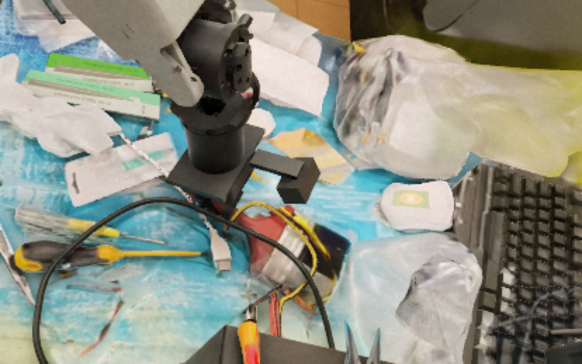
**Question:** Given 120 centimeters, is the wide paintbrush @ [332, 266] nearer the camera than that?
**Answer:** Yes

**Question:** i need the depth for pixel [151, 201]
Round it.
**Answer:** ~53 centimeters

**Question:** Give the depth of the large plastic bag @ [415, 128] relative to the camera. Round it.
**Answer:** ~70 centimeters

